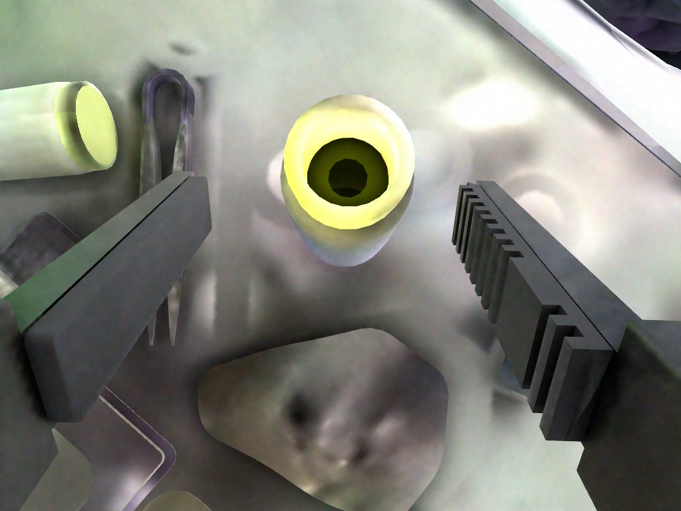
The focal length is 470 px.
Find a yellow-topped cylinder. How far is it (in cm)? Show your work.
Location: (321, 155)
Opposite edges: (280, 180), (415, 180)
Size in the image = 415 − 280 = 135 px
Physical size ≈ 3.0 cm
Distance from the camera = focal length × physical size ÷ size in the image = 470 × 3.0 ÷ 135 = 10.4 cm
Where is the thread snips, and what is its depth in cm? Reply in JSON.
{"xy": [182, 163], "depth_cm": 19.7}
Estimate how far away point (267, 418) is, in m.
0.183
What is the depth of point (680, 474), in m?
0.036
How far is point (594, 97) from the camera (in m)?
0.266
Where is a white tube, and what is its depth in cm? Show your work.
Location: (72, 123)
Opposite edges: (52, 82), (60, 176)
Size in the image = √((60 − 52)² + (176 − 82)²) = 94 px
Physical size ≈ 3.5 cm
Distance from the camera = focal length × physical size ÷ size in the image = 470 × 3.5 ÷ 94 = 17.5 cm
